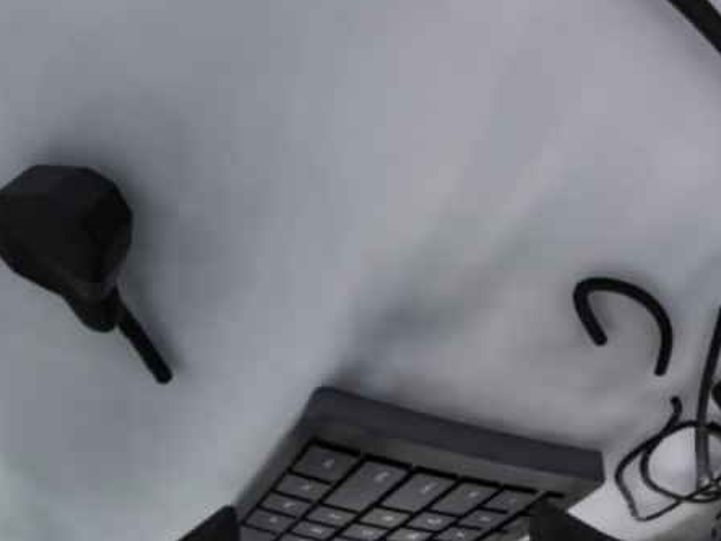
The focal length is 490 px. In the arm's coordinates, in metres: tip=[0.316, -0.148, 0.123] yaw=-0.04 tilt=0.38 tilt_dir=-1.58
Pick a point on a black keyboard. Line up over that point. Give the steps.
Black keyboard: at (314, 533)
Going straight down, the gripper lands at: (383, 449)
Gap right in the image ~ -0.027 m
Gap up in the image ~ -0.069 m
Image right, in the arm's axes = (cos(yaw), sin(yaw)) = (cos(-0.04), sin(-0.04)) = (0.999, -0.040)
Image up, in the arm's axes = (-sin(yaw), cos(yaw)) = (0.040, 0.999)
Move = gap right * image right + gap up * image up = -0.027 * (0.999, -0.040) + (-0.069) * (0.040, 0.999) = (-0.030, -0.068) m
New position = tip + move = (0.316, -0.148) + (-0.030, -0.068) = (0.286, -0.216) m
Distance to move = sqrt((-0.030)**2 + (-0.068)**2) = 0.074 m
Already lined up (within 0.02 m)? 0.074 >= 0.02, so no
